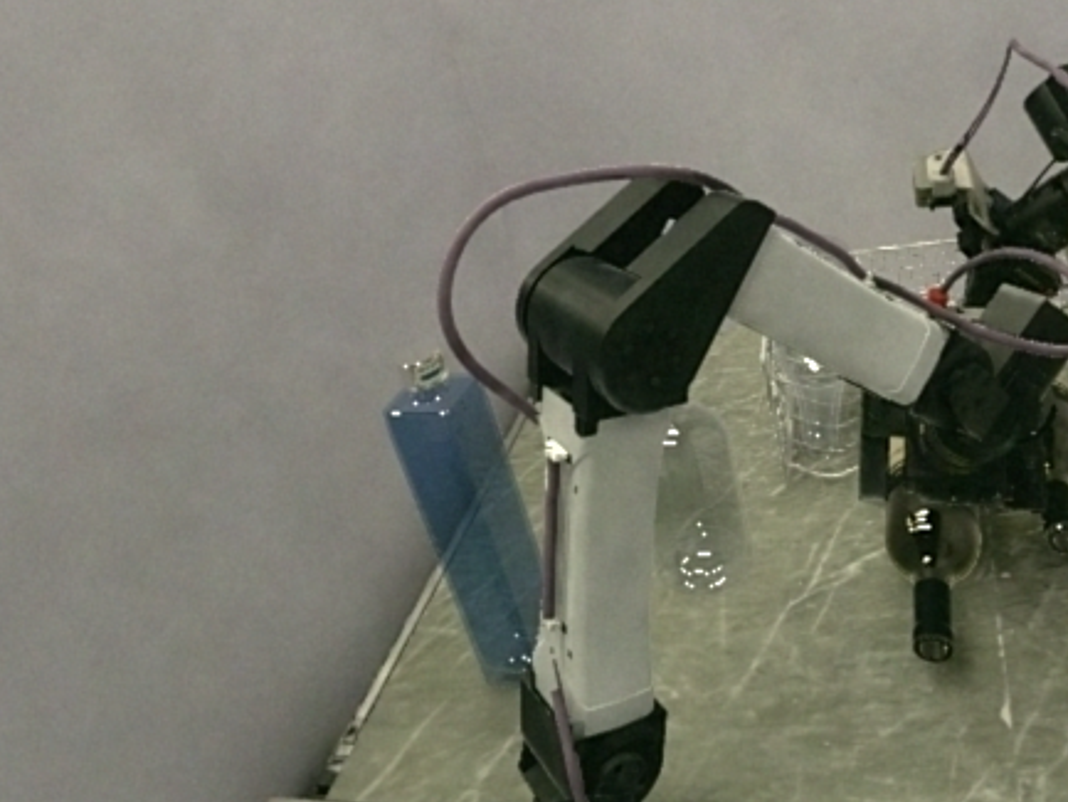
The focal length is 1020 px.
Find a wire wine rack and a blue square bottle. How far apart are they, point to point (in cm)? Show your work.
Wire wine rack: at (768, 373), depth ~ 94.2 cm
Blue square bottle: at (501, 628), depth ~ 81.3 cm
Gap in the image plane ~ 30.6 cm
Depth gap = 94.2 - 81.3 = 12.9 cm
Distance = sqrt(gap in the image plane**2 + depth gap**2) = sqrt(30.6**2 + 12.9**2) = 33.2 cm
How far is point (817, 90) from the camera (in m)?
1.147
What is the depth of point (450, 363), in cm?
115.7
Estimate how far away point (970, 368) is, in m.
0.632
